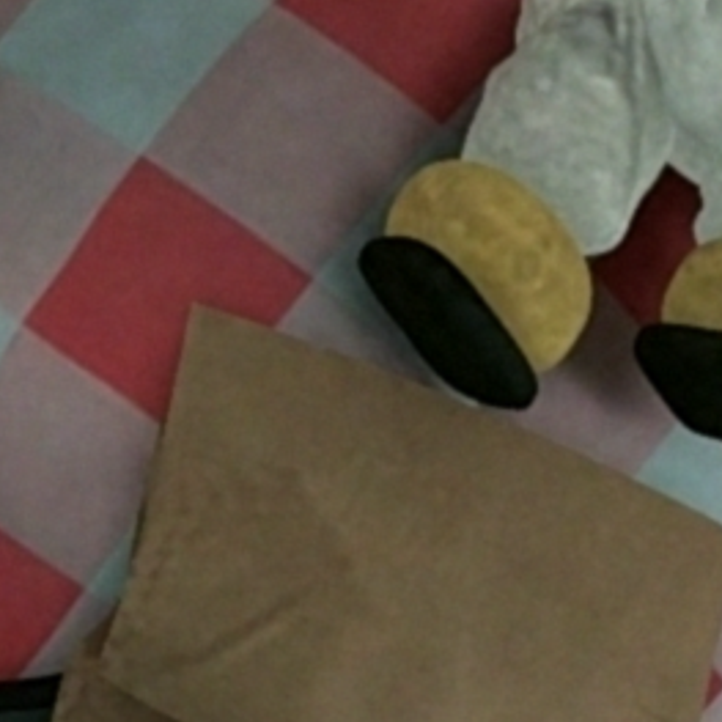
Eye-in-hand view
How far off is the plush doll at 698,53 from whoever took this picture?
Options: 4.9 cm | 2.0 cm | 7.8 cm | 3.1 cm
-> 7.8 cm
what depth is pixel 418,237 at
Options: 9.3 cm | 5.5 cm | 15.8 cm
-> 9.3 cm
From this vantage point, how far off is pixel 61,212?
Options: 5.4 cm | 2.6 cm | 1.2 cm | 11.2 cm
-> 11.2 cm
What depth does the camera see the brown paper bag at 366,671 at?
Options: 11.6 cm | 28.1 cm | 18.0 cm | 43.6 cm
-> 11.6 cm
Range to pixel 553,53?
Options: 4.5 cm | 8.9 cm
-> 8.9 cm
